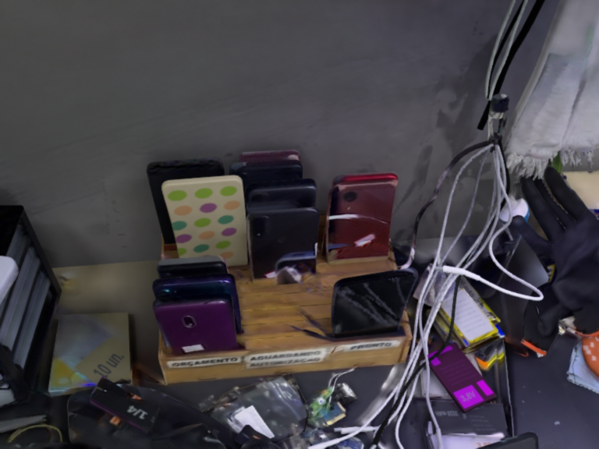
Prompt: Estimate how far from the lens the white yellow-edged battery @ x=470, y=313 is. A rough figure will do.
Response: The white yellow-edged battery @ x=470, y=313 sits about 76 centimeters away.

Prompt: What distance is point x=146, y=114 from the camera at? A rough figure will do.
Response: It's 67 centimeters away.

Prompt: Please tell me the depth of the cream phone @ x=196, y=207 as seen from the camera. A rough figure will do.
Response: 68 centimeters from the camera.

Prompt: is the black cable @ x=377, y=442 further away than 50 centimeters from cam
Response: Yep

